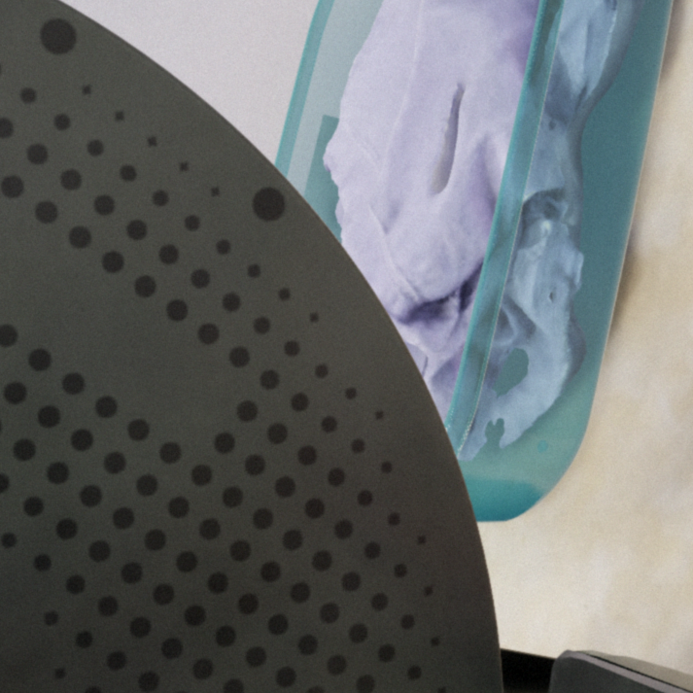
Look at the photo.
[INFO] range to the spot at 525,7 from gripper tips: 43.7 cm
